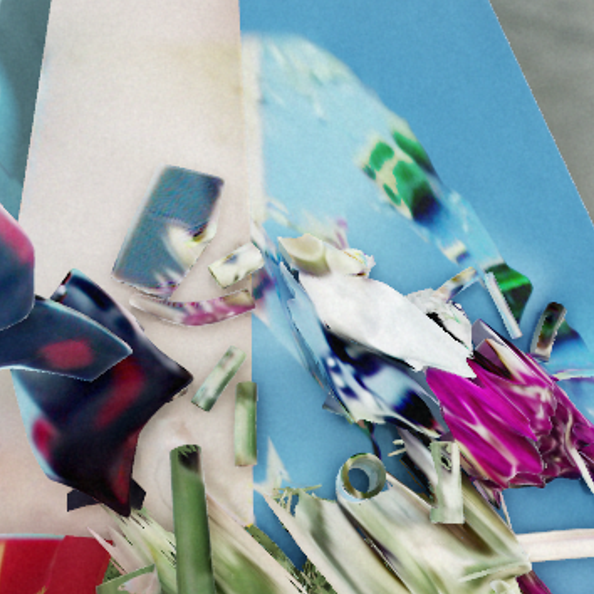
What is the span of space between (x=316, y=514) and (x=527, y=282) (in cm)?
29.8

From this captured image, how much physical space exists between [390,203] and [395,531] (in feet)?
1.043

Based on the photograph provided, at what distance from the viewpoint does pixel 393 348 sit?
35.4 centimetres

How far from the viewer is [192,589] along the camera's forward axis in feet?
0.874

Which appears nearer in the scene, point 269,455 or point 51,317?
point 51,317

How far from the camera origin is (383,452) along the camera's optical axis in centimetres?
34.0

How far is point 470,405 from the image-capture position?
315mm

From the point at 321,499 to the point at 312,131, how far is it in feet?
1.297

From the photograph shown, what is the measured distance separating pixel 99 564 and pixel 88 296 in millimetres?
203

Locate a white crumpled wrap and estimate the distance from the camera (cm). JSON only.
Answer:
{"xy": [385, 324], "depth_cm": 36.5}

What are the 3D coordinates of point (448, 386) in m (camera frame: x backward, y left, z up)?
(-0.328, -0.122, -0.073)

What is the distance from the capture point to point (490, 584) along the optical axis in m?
0.273

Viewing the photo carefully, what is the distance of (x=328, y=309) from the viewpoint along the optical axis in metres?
0.380

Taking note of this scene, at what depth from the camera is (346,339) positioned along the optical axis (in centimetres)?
37.5

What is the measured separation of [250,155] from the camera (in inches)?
19.51

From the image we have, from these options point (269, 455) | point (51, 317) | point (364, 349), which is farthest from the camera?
point (364, 349)

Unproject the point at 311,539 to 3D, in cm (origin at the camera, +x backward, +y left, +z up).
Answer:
(-29.7, -1.1, -17.6)

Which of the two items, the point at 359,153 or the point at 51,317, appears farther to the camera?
the point at 359,153
